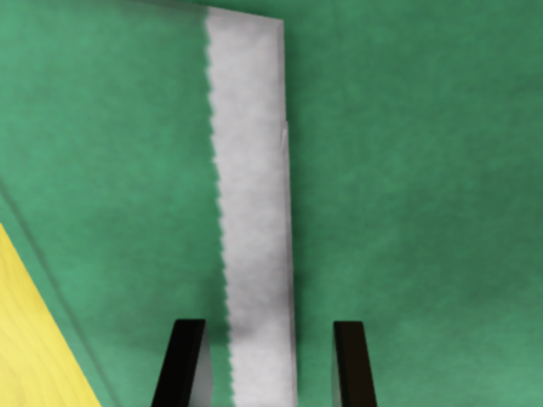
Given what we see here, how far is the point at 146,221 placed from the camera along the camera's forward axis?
11.8cm

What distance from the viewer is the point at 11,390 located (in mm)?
158

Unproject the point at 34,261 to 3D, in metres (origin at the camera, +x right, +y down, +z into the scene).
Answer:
(-0.055, 0.013, 0.126)

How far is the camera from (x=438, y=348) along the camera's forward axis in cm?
13.7

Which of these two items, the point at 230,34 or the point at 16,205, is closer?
the point at 230,34

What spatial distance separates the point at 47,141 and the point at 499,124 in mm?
94

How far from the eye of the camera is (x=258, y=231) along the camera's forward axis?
0.117 metres

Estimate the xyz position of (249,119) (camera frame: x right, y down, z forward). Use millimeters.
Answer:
(-4, -17, 105)

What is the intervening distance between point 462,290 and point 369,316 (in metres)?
0.024

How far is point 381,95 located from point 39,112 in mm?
69

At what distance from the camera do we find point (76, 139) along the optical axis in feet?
0.360

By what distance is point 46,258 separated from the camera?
0.408 feet

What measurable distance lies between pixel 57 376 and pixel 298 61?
0.114 m

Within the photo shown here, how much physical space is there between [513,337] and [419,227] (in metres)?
0.044

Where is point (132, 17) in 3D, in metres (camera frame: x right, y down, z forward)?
(-0.025, -0.034, 0.098)

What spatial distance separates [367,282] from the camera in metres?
0.128

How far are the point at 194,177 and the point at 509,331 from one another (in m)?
0.090

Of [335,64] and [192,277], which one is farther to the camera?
[192,277]

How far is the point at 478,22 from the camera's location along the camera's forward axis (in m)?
0.099

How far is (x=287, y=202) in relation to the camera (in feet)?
0.377
